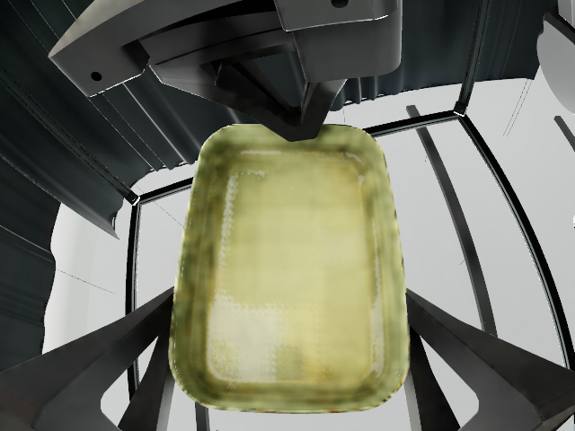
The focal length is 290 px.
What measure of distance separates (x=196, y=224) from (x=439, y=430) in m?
0.123

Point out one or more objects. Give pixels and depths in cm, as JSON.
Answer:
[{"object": "drip tray", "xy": [268, 318], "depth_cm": 11.2}]

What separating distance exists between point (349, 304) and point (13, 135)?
174.9 centimetres

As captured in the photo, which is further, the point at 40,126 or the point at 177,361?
the point at 40,126

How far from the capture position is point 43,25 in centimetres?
83.5

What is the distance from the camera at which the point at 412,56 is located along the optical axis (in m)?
1.475

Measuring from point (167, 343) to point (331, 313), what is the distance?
0.064 metres

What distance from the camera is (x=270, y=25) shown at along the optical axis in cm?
6.3

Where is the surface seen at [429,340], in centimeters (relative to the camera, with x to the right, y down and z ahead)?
(4.3, 3.8, 7.7)

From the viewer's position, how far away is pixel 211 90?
0.090 metres

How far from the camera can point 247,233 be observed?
0.424 ft

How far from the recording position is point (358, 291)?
117mm

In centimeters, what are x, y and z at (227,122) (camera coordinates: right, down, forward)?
(-35.9, -55.9, 168.9)

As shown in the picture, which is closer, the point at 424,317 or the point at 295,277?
the point at 424,317

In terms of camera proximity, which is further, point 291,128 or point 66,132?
point 66,132

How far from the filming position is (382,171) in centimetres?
12.7

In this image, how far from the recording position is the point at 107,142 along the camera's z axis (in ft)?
5.051
